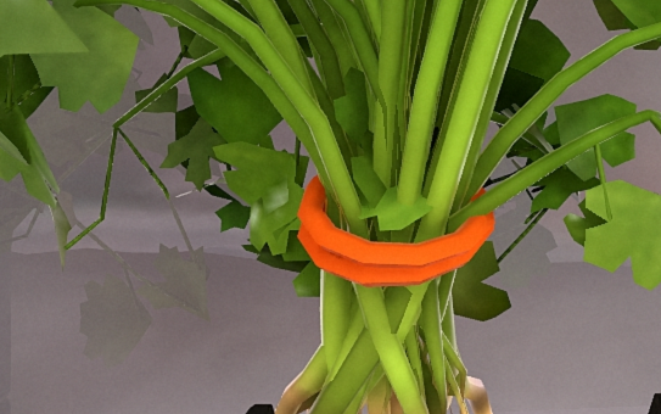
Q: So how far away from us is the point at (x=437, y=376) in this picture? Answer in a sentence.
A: Seen from the camera, the point at (x=437, y=376) lies at a depth of 11.9 cm.
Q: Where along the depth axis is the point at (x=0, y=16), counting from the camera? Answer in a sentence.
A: From the lens, the point at (x=0, y=16) is about 10.3 cm away.
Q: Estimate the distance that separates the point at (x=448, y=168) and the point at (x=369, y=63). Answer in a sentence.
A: The estimated distance from the point at (x=369, y=63) to the point at (x=448, y=168) is 1.9 cm.
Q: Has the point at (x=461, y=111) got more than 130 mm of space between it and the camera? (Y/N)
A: N
